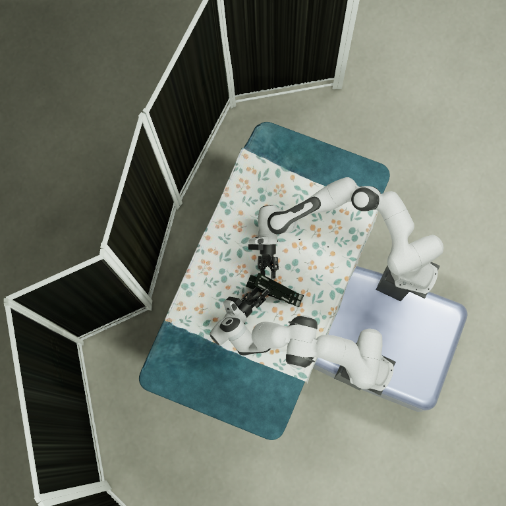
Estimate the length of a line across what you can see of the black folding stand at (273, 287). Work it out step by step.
Real size ~ 27.0 cm
Endpoints: (249, 278), (302, 299)
Size in the image = sqrt((302 - 249)**2 + (299 - 278)**2) = 57 px
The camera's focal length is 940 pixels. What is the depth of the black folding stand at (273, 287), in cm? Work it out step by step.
Depth = focal length * real size / size in the image = 940 * 27.0 / 57 = 445.3 cm
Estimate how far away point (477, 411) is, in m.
5.020
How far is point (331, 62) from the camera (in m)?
5.032
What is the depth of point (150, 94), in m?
5.413
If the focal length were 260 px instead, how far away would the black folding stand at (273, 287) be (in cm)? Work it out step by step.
Depth = focal length * real size / size in the image = 260 * 27.0 / 57 = 123.2 cm
